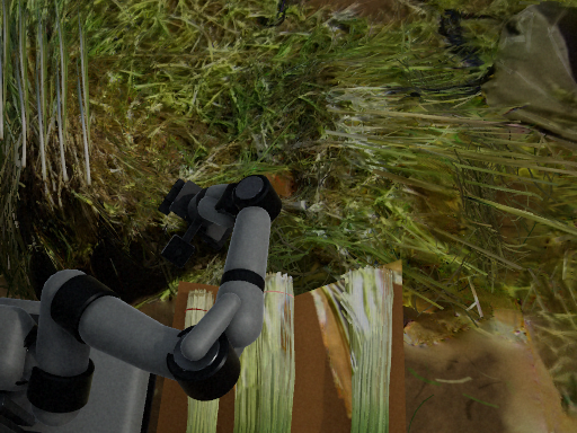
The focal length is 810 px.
depth to the spot at pixel <442, 284>	1.89 m
the spot at pixel <494, 88> depth estimate	2.16 m
the grey sack at <515, 87> or the spot at pixel <310, 253> nearer camera	the spot at pixel <310, 253>
camera range to the spot at pixel <167, 232>	1.90 m
Euclidean distance the grey sack at <515, 87> to the spot at pixel <52, 91>	1.20 m
the spot at pixel <40, 56> observed depth	1.85 m
